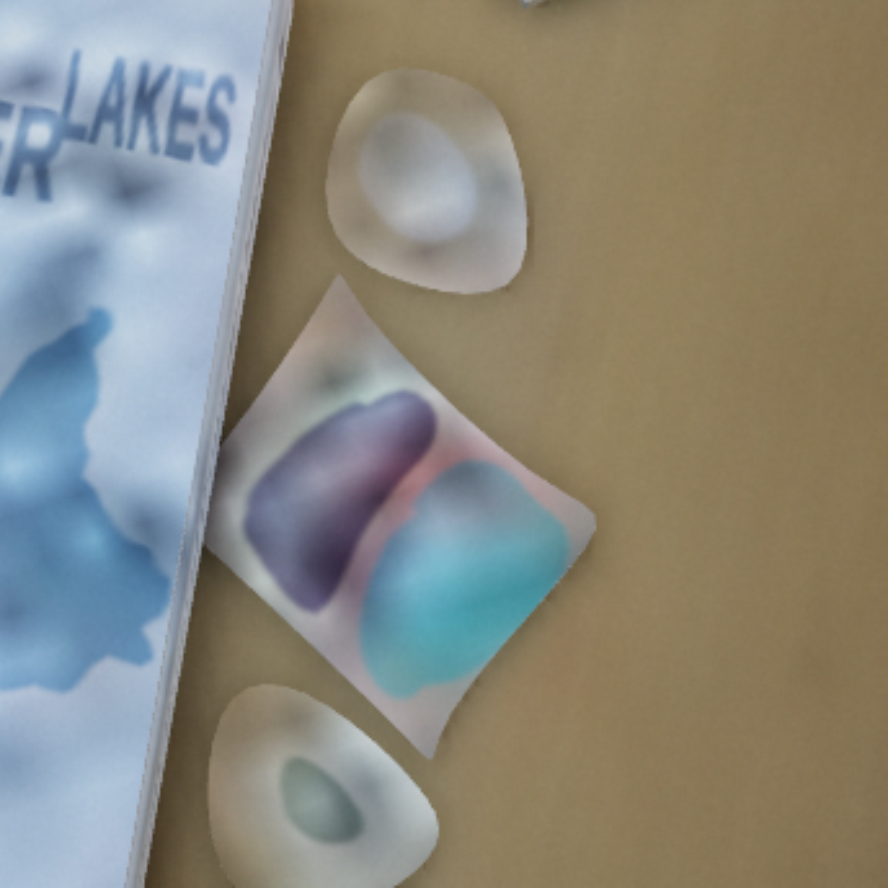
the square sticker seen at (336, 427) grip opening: 6.9 cm
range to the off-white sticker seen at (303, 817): 109.2 cm
